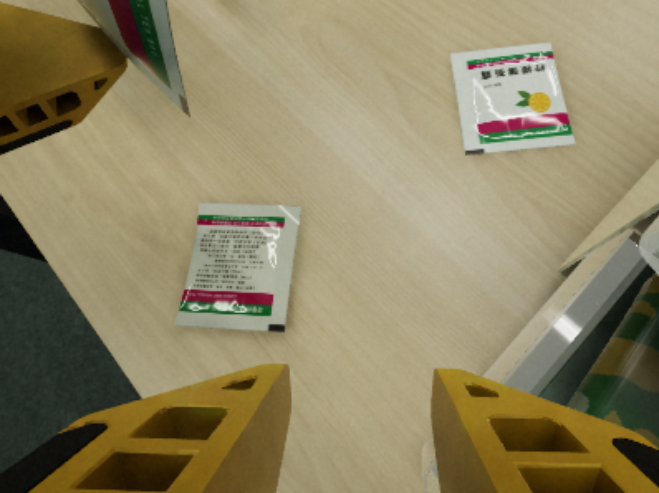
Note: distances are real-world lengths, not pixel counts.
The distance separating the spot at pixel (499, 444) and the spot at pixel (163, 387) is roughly 25 centimetres.
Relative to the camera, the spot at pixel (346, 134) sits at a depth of 29 centimetres.
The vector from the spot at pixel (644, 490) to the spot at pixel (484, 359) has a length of 20 centimetres.
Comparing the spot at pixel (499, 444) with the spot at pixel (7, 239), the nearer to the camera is the spot at pixel (499, 444).
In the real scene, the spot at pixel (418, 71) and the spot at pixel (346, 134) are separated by 7 centimetres, point to point.
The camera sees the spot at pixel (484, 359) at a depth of 24 centimetres.
